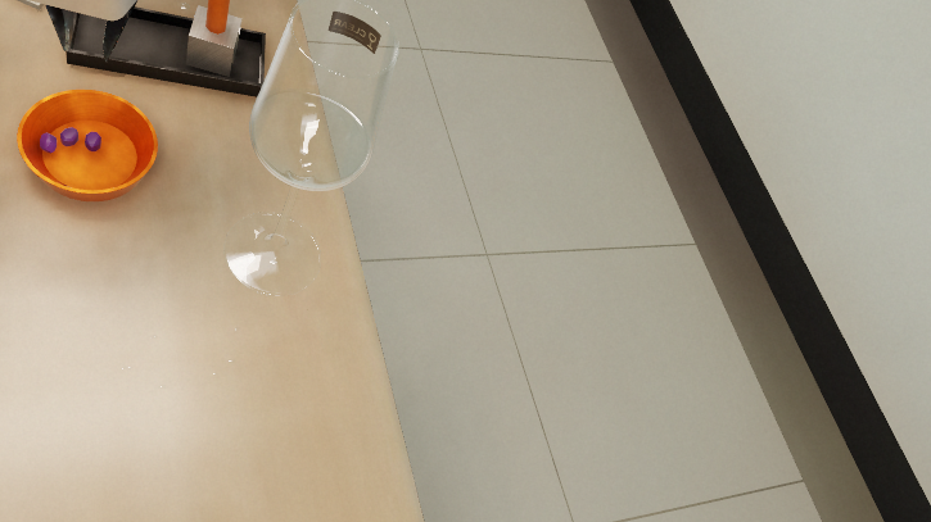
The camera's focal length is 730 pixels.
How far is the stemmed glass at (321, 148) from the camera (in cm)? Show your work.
Physical span ≈ 7.1 cm
Edges: (249, 130), (368, 161)
Span in pixels = √((368 − 249)² + (161 − 130)²) = 123 px
Depth = focal length × physical span / span in pixels = 730 × 7.1 / 123 = 42.1 cm
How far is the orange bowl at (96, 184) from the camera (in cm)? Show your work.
Physical span ≈ 9.8 cm
Edges: (43, 98), (133, 187)
Span in pixels = √((133 − 43)² + (187 − 98)²) = 127 px
Depth = focal length × physical span / span in pixels = 730 × 9.8 / 127 = 56.3 cm
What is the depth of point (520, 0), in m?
2.052
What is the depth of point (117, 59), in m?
0.587
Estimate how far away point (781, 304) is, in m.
1.802
